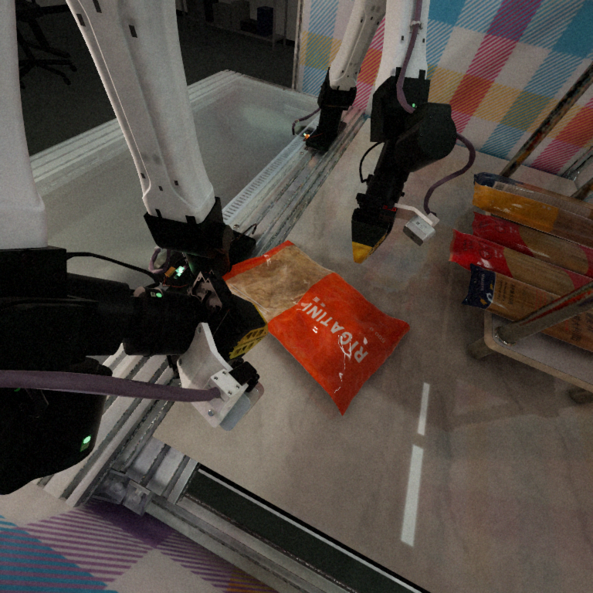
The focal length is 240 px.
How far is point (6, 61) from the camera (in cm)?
9.4
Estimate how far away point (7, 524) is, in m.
0.191
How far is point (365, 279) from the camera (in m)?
0.469
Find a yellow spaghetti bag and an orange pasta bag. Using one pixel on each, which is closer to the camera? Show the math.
Yellow spaghetti bag: at (511, 207), depth ≈ 48.8 cm
Orange pasta bag: at (310, 300), depth ≈ 37.0 cm
Depths: 37.0 < 48.8
Answer: orange pasta bag
